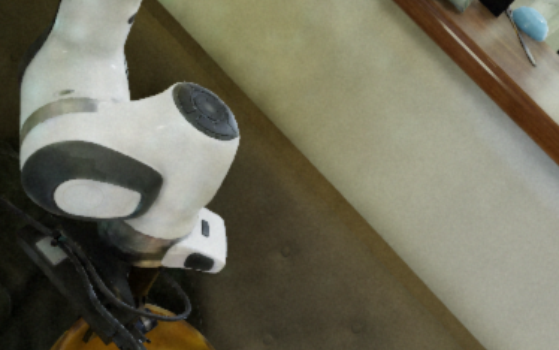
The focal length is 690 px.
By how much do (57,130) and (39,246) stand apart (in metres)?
0.138

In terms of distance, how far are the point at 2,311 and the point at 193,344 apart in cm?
26.9

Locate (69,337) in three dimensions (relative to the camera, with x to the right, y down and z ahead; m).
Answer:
(-0.219, 0.170, 0.736)

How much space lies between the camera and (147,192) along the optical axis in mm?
582

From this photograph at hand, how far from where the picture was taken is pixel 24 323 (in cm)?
95.5

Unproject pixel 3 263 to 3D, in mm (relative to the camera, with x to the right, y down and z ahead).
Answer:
(-377, 122, 966)

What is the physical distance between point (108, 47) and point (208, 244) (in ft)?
0.705

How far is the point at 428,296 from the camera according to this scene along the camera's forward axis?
1.135 meters

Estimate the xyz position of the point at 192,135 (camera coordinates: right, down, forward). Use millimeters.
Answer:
(-72, -33, 573)

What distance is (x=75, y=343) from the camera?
80.5cm

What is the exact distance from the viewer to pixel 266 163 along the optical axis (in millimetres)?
1068

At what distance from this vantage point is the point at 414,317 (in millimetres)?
1041

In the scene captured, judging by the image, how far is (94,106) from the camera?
0.577 meters

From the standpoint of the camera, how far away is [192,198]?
0.616 meters

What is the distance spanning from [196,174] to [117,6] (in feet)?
0.511

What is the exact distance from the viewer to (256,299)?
109.9 centimetres

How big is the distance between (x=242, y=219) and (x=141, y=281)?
38.8 centimetres
